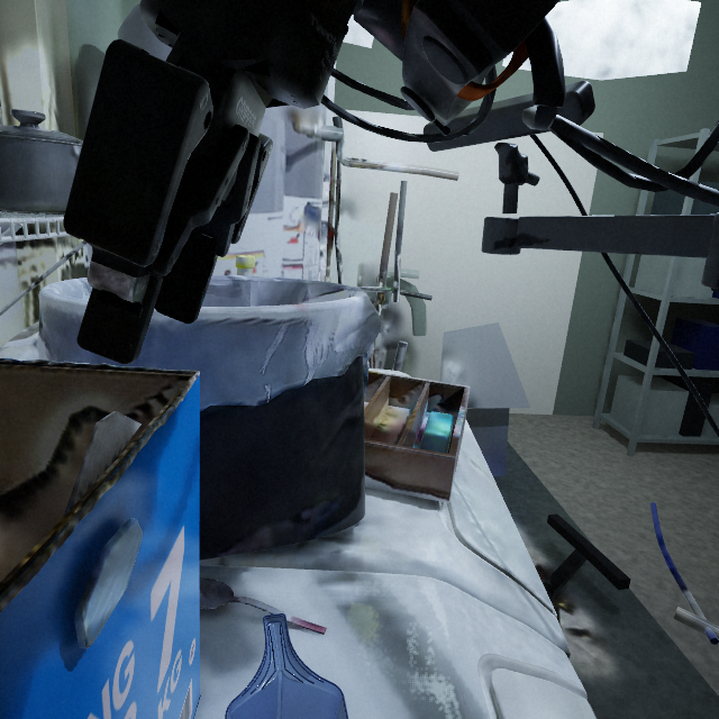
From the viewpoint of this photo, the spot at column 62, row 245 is 121.2 cm away.
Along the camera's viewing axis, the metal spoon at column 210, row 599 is 45.2 cm out.
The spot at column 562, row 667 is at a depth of 49.8 cm.
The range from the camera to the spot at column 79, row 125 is 146.3 cm.
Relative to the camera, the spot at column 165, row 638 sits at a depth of 27.1 cm.
